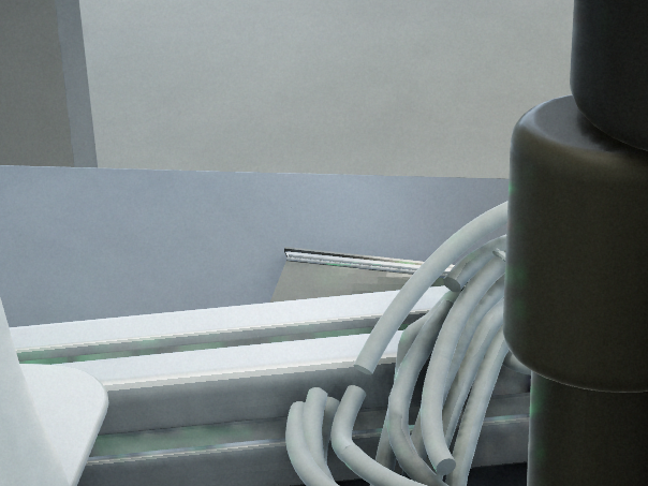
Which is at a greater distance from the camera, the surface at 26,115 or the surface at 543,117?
surface at 26,115
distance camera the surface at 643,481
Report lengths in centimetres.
31.8
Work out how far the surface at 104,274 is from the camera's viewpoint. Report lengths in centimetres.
87.8
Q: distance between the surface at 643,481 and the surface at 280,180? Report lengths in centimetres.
61.7
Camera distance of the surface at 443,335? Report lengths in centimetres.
70.4
